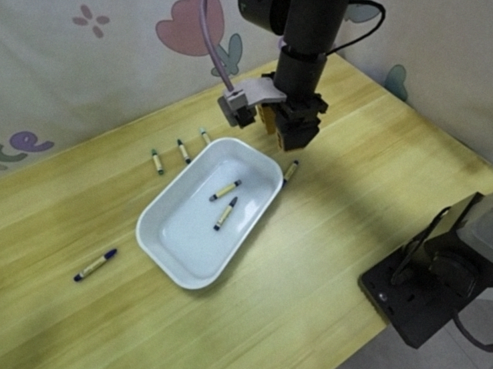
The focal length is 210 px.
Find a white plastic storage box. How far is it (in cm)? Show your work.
Pixel: (180, 239)
Edge pixels: (159, 266), (266, 155)
Span in the image = √((266 − 159)² + (266 − 155)²) = 154 px
Actual span ≈ 24.7 cm
Depth = focal length × actual span / span in the image = 210 × 24.7 / 154 = 33.7 cm
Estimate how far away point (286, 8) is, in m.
0.231
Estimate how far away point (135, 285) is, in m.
0.342
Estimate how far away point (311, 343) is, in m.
0.294
